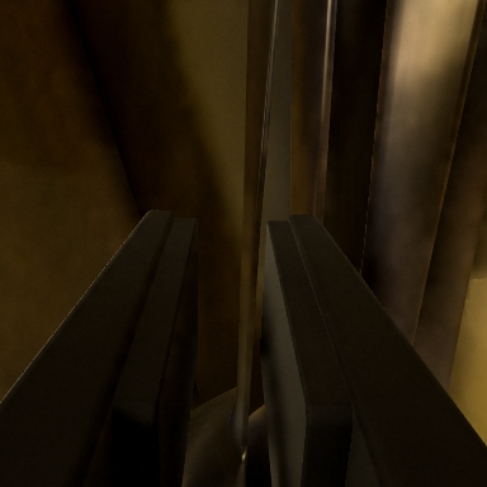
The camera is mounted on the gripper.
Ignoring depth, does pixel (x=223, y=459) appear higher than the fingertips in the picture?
No
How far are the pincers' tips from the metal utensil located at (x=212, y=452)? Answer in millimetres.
38 millimetres
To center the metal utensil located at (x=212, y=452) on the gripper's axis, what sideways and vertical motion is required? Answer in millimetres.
Left by 4 millimetres, down by 37 millimetres
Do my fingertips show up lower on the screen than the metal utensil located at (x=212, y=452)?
No
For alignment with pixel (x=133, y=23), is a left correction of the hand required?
Yes
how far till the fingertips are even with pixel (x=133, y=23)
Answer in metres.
0.060 metres
